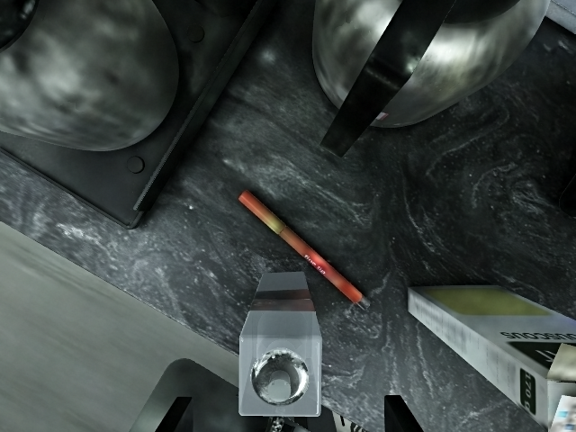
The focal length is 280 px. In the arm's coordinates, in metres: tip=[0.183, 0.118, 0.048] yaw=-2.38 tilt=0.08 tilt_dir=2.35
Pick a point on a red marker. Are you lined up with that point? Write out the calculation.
Red marker: pixel (328, 272)
Spot straight below the gripper: (288, 386)
Error right in the picture ≈ 0.042 m
Error up in the picture ≈ 0.029 m
Picture right, in the arm's axes = (cos(yaw), sin(yaw)) = (cos(-2.38), sin(-2.38)) = (-0.724, -0.690)
Picture up, in the arm's axes = (-sin(yaw), cos(yaw)) = (0.690, -0.724)
Move = error right × picture right + error up × picture up = 0.042 × (-0.724, -0.690) + 0.029 × (0.690, -0.724) = (-0.010, -0.050) m
New position = tip + move = (0.183, 0.118) + (-0.010, -0.050) = (0.173, 0.068) m
Length of the move = √((-0.010)² + (-0.050)²) = 0.051 m
Lined up (within 0.02 m)? 0.051 ≥ 0.02, so no
